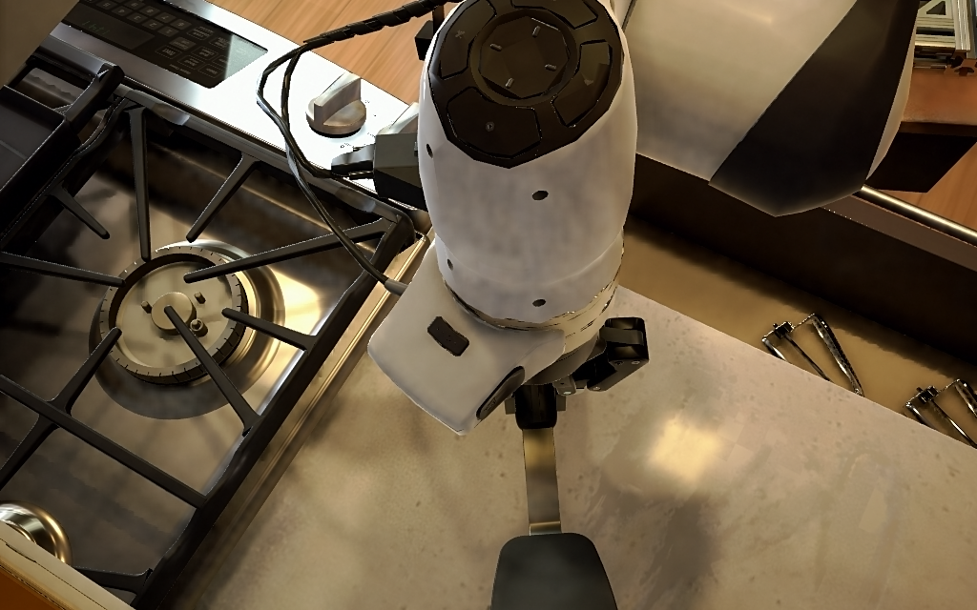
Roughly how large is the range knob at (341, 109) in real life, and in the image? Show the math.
Actual span ≈ 5.5 cm
Endpoints: (314, 132), (361, 93)
Span in the image = √((361 - 314)² + (132 - 93)²) = 61 px
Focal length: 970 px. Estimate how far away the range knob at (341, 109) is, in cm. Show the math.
Depth = focal length · actual span / span in the image = 970 · 5.5 / 61 = 87.5 cm
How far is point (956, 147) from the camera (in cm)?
105.2
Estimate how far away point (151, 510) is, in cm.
73.4
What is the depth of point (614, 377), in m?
0.594
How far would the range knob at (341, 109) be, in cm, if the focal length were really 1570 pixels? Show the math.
Depth = focal length · actual span / span in the image = 1570 · 5.5 / 61 = 141.6 cm
